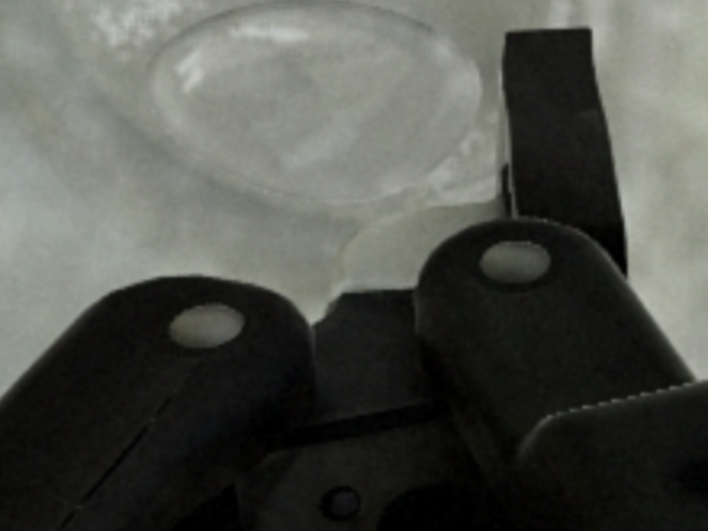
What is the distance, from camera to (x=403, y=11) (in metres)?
0.23

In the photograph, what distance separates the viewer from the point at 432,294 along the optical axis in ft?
0.39

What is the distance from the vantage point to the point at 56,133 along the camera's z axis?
24.5 cm

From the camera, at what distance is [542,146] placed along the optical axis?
0.14 m

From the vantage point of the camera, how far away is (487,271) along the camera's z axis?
120 mm

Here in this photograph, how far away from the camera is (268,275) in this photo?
0.803ft

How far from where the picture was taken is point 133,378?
0.371 ft

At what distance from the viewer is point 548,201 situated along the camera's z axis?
134 millimetres

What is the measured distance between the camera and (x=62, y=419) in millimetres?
109
